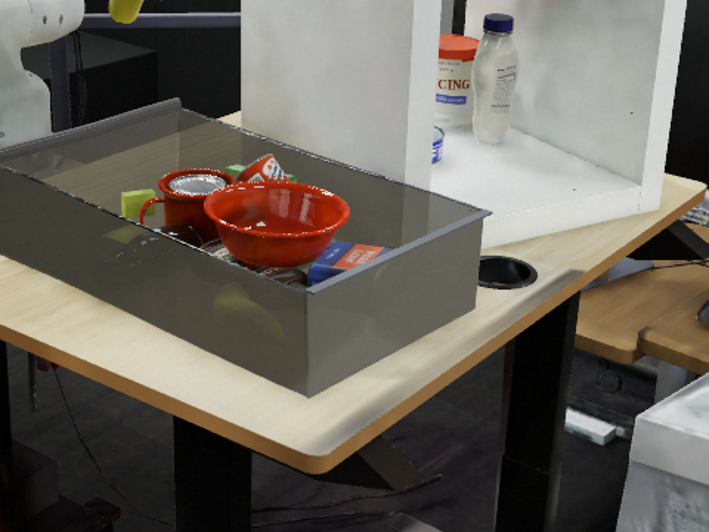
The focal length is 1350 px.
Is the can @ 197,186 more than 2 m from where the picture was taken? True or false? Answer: False.
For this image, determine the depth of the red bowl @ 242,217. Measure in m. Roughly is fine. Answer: 1.5
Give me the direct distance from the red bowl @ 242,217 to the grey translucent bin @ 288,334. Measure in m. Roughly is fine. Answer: 0.3
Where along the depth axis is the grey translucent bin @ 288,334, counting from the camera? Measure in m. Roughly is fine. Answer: 1.3
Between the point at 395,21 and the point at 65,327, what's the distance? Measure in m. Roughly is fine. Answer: 0.5
